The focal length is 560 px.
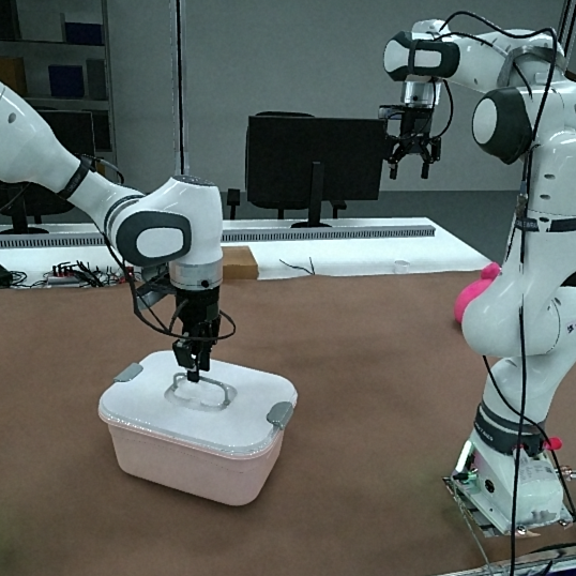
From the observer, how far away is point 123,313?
1.64 m

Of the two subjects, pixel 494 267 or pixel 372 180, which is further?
pixel 372 180

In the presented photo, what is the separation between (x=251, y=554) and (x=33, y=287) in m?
1.25

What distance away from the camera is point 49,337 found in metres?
1.49

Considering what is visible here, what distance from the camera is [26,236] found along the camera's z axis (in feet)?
6.90

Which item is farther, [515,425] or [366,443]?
[366,443]

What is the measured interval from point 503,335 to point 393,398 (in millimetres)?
495

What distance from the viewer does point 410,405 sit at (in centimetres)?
130.2

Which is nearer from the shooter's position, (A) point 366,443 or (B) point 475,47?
(B) point 475,47

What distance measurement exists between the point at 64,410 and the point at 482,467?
0.86 m

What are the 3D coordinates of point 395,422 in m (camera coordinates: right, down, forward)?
(0.240, 0.300, 1.239)

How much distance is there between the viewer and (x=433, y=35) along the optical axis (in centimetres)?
117.6

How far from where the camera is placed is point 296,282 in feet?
6.31

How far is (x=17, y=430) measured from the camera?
44.80 inches

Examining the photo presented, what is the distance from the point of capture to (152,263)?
0.84m

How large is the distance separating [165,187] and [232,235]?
1.43 meters

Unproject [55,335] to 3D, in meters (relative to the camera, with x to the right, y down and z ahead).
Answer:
(-0.628, 0.129, 1.498)

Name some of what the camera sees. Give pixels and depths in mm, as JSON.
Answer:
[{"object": "light pink box", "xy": [161, 466], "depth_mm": 988}, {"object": "white box lid", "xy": [158, 395], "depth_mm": 1019}]
